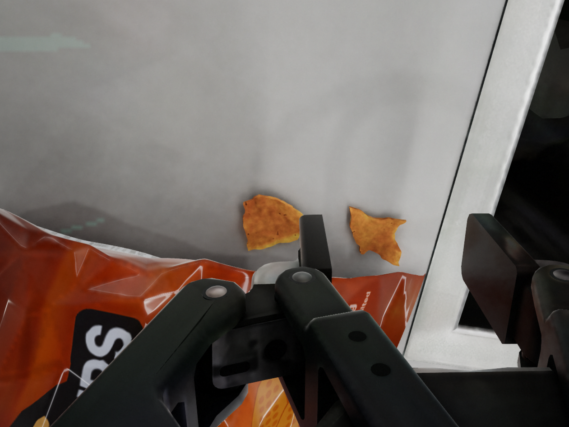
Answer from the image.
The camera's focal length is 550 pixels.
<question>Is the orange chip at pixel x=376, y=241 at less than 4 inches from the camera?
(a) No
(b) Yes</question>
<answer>a</answer>
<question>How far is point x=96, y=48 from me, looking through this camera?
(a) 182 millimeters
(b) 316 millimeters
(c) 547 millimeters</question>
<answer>a</answer>
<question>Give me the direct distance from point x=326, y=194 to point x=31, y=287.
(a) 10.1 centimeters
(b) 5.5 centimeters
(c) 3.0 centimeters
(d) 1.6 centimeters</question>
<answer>a</answer>
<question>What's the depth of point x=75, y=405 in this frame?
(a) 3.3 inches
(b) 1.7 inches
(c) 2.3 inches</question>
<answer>a</answer>
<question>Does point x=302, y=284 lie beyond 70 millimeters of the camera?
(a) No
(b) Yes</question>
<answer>b</answer>
